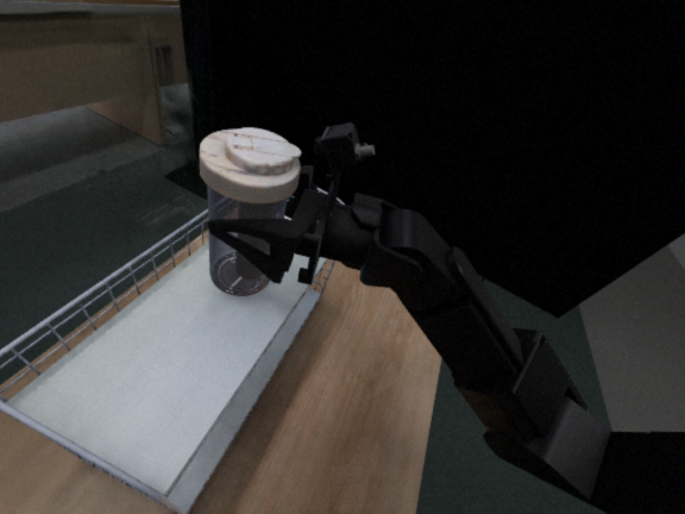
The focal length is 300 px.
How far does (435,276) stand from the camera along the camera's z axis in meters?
0.286

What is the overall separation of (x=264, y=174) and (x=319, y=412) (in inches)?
16.49

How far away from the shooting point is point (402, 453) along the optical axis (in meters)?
0.494

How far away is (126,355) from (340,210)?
0.250m

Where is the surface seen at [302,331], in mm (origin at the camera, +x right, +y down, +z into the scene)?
(-75, 147, 595)

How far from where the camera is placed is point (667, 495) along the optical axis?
25.1 cm

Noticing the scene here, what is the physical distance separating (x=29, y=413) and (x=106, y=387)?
0.049 meters

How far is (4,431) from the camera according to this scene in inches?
15.55

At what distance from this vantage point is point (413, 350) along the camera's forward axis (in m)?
0.633

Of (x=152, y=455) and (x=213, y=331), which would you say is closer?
(x=152, y=455)

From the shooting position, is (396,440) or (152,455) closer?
(152,455)

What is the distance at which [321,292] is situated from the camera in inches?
25.44

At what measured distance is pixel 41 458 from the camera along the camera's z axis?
387 mm

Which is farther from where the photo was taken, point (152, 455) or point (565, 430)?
point (565, 430)

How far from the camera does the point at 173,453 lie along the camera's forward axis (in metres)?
0.258

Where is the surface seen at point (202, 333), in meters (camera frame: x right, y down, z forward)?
(-0.150, 0.084, 0.332)

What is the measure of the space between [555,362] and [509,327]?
7.7 centimetres
